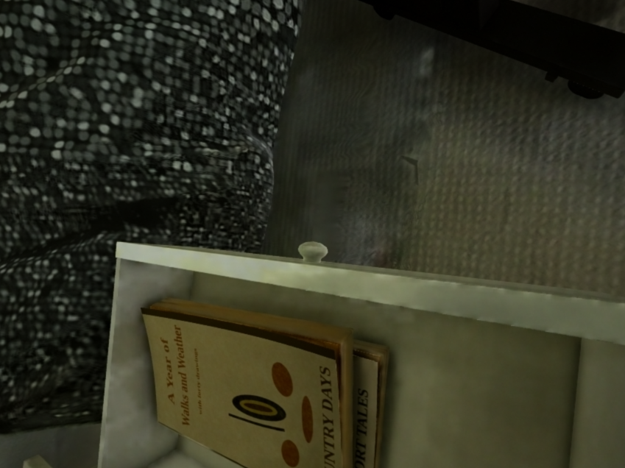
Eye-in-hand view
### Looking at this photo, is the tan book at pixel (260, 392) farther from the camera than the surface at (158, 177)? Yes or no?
No.

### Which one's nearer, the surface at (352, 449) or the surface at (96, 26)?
The surface at (352, 449).

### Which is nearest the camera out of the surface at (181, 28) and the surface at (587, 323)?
The surface at (587, 323).

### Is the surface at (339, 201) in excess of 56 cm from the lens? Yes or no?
Yes.

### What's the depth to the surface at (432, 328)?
Around 18.6 cm.

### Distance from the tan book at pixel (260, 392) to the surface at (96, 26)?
Around 34.5 cm.

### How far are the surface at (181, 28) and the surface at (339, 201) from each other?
Around 60.6 cm.

